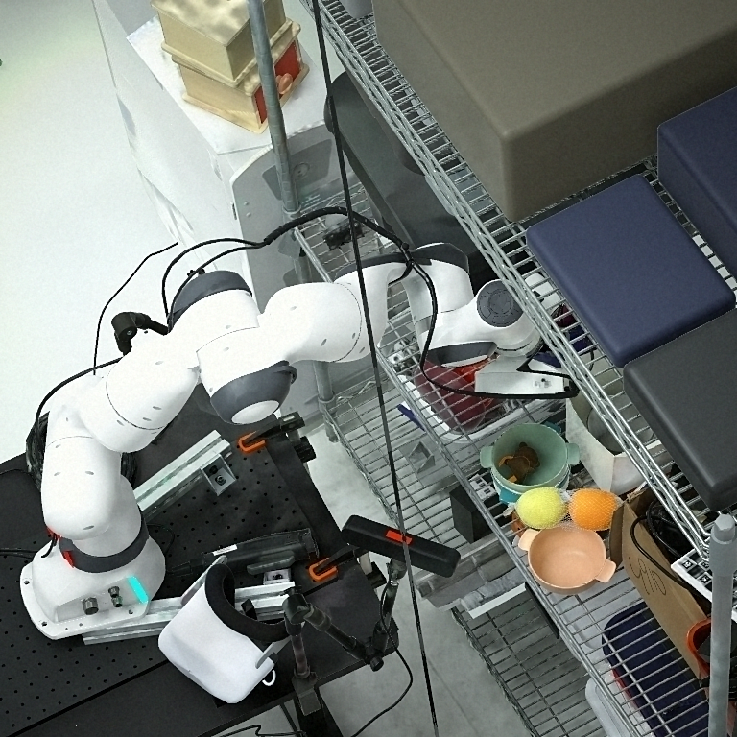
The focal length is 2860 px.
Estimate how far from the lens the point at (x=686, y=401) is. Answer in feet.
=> 11.5 feet
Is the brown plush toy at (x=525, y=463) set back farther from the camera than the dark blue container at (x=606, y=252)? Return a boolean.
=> true
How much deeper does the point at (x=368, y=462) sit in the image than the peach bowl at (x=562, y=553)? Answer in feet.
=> 3.3 feet
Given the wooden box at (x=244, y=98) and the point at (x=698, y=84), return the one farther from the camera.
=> the wooden box at (x=244, y=98)
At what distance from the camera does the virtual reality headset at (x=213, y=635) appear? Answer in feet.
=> 13.9 feet
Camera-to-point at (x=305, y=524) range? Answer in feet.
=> 14.7 feet
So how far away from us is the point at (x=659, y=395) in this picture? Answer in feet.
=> 11.6 feet
